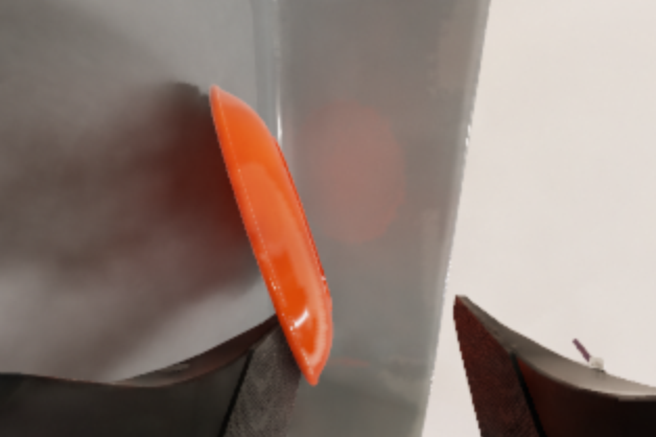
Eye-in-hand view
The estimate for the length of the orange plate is 5 inches.
